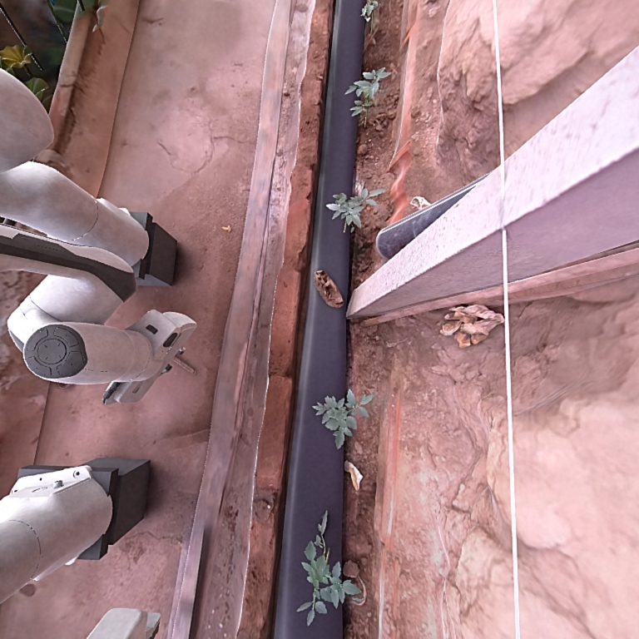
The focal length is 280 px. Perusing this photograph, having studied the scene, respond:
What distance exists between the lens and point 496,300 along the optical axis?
0.451m

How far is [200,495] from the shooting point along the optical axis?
2.285ft

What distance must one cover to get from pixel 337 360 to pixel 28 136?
1.993 ft

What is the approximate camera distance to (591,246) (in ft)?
0.828

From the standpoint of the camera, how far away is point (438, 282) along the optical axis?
0.372m

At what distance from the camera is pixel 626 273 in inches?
12.26

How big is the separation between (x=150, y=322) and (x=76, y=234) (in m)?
0.238

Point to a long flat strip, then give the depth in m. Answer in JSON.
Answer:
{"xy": [261, 189], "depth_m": 0.828}

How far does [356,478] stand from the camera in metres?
0.613

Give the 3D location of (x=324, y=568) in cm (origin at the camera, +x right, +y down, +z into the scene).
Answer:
(0.8, 44.4, 49.6)

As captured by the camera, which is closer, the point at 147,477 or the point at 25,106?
the point at 25,106

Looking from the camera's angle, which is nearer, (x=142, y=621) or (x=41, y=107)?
(x=142, y=621)

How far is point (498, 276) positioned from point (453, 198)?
15.8 cm

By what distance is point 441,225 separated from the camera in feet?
1.058

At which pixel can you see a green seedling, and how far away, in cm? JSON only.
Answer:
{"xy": [371, 91], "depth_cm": 65.9}

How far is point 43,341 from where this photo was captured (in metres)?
0.349

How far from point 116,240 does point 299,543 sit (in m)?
0.760

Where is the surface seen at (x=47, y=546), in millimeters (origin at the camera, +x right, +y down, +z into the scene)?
(-461, 385, 473)

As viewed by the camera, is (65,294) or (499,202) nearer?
(499,202)
